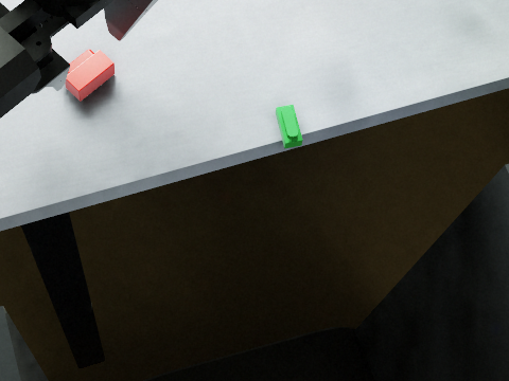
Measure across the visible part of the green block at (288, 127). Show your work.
Physical span ≈ 3.0 cm
Endpoints: (283, 106), (294, 147)
Span in the image = √((294 − 283)² + (147 − 106)²) = 42 px
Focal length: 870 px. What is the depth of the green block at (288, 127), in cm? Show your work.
Depth = focal length × physical span / span in the image = 870 × 3.0 / 42 = 62.1 cm
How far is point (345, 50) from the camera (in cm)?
64.8
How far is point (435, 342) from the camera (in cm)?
85.1
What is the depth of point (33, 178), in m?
0.57
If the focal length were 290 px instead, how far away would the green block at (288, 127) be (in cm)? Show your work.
Depth = focal length × physical span / span in the image = 290 × 3.0 / 42 = 20.7 cm
